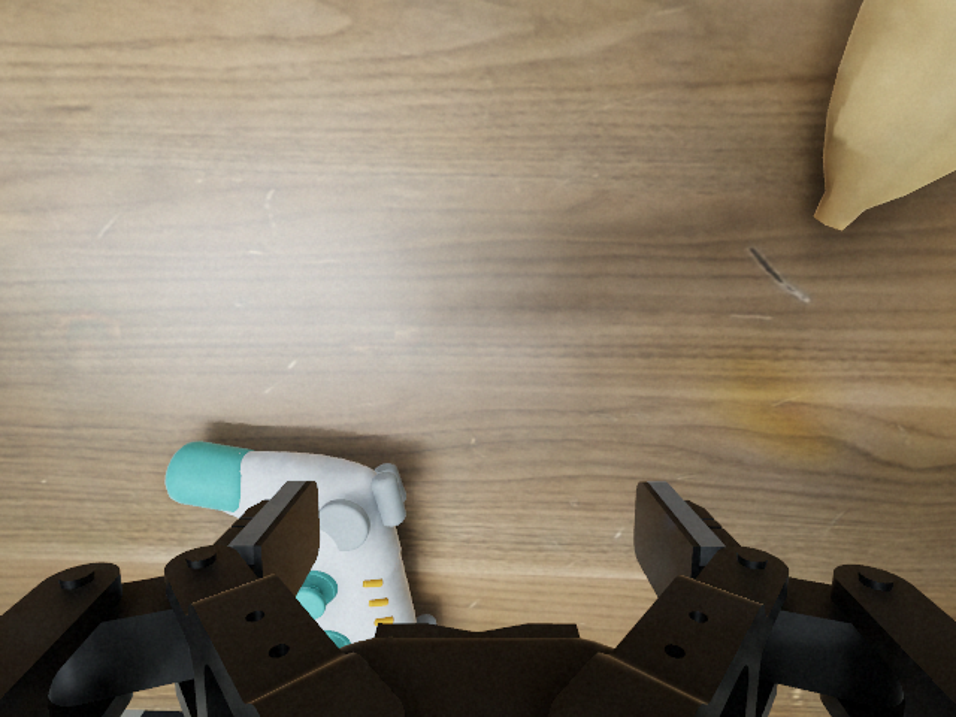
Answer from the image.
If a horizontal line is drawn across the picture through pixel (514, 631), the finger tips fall above it.
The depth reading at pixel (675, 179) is 22.5 cm.
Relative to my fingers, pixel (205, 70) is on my left.
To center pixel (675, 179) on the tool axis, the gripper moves 8.4 cm to the right and 10.3 cm up.
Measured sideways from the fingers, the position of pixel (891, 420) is 20.1 cm to the right.
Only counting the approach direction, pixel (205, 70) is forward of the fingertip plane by 8.8 cm.
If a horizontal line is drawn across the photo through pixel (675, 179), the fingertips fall below it.
